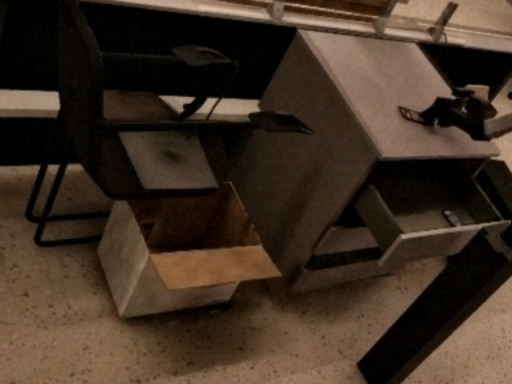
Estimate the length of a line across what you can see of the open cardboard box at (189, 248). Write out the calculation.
Physical size: about 56.0 cm
Edge pixels: (101, 264), (258, 236)
Size in the image = sqrt((258 - 101)^2 + (264 - 236)^2) = 159 px
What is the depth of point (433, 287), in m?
2.354
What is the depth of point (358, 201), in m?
2.302
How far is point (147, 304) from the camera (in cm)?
232.7
